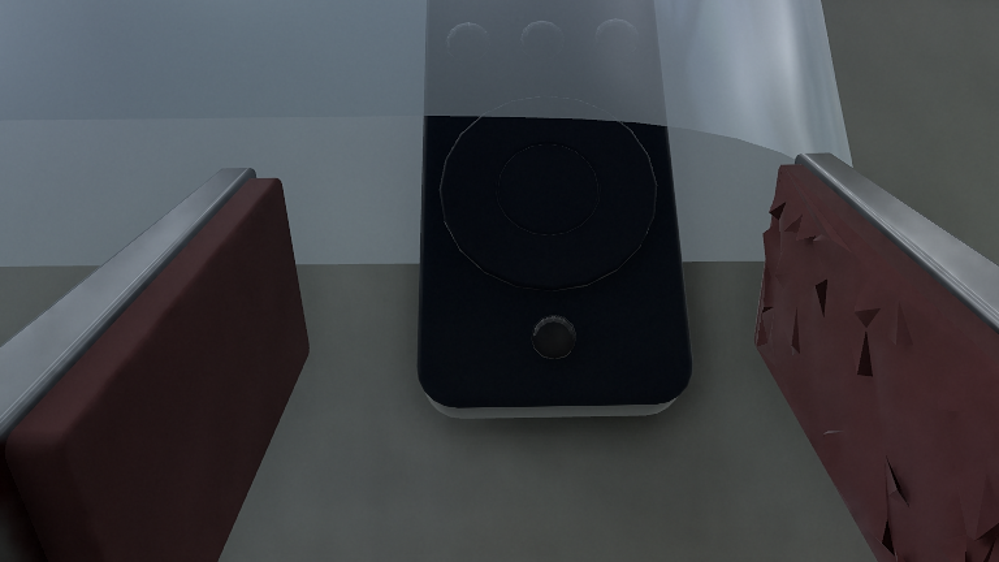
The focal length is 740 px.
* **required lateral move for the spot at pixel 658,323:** Right
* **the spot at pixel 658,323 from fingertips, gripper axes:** 1.8 cm right, 1.5 cm down, 1.3 cm forward
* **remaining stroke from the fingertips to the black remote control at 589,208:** 1 inch
